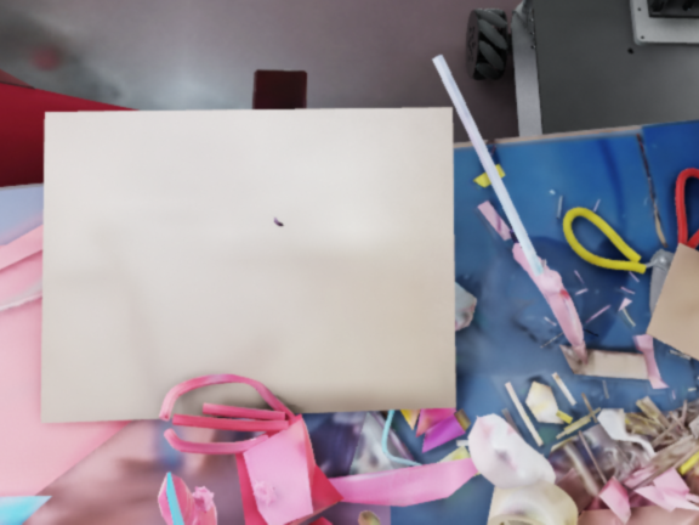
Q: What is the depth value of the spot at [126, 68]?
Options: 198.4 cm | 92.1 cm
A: 198.4 cm
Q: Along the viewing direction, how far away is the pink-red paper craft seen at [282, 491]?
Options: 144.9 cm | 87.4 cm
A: 87.4 cm
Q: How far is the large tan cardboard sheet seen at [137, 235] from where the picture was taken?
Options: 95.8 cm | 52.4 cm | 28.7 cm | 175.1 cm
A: 95.8 cm
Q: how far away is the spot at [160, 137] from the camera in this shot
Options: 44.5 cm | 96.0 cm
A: 96.0 cm
